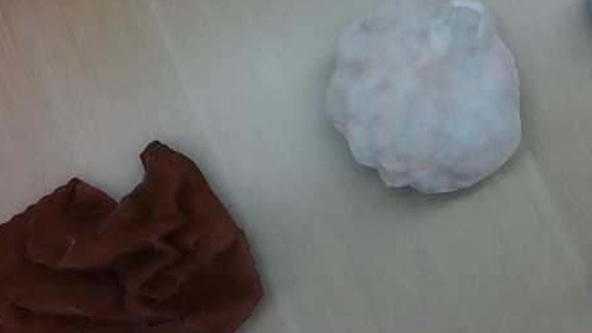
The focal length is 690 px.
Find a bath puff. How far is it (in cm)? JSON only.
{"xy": [403, 100], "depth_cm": 38.1}
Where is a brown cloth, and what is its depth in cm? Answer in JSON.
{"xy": [70, 283], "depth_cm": 43.5}
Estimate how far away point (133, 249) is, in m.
0.42
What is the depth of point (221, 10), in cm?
46.7
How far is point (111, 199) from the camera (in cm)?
44.8
